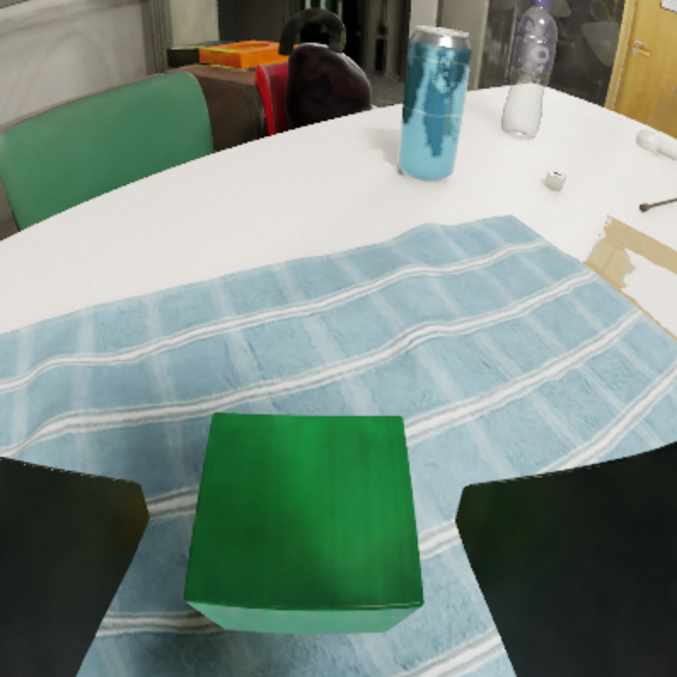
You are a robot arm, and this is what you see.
Estimate the true distance between the water bottle @ (520, 127) and the blue can @ (449, 77). Round it. Don't use digits.
eleven inches

Estimate the distance that separates the surface at (561, 464) and the green block @ (299, 486). Round it. Don't use digits.
seven inches

What's the range from the camera to the surface at (152, 183)? Round it. Don't use digits.
seventeen inches

Could you estimate how much farther the water bottle @ (520, 127) is from the camera than the green block @ (299, 486)? Round it. Don't use digits.
nineteen inches

